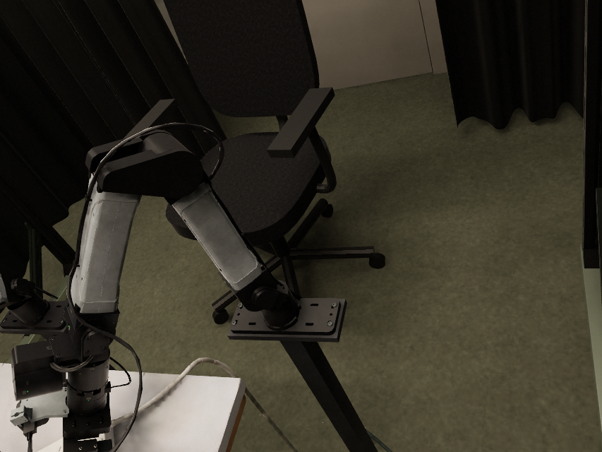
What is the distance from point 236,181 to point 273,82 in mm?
320

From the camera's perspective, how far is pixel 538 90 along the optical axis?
6.436ft

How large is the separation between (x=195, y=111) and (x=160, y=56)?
11.84 inches

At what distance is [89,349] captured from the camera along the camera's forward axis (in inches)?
27.00

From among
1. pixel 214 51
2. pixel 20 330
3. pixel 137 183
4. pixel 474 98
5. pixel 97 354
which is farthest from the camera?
pixel 474 98

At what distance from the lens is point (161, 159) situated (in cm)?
62.7

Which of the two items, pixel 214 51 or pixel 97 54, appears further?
pixel 97 54

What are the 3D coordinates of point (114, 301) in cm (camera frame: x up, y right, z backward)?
(-10.2, -25.0, -69.5)

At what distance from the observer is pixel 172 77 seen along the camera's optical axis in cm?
230.4

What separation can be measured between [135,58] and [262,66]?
101.6 centimetres

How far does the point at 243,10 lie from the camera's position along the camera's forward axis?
1.47m

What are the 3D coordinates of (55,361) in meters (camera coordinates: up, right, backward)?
(-0.183, -0.330, -0.693)

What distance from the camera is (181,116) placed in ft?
8.39

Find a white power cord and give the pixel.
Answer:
[172,386]

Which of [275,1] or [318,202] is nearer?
[275,1]

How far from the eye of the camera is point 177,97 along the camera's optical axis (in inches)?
92.86

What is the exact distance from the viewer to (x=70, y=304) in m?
0.67

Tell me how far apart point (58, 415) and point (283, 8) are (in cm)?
113.0
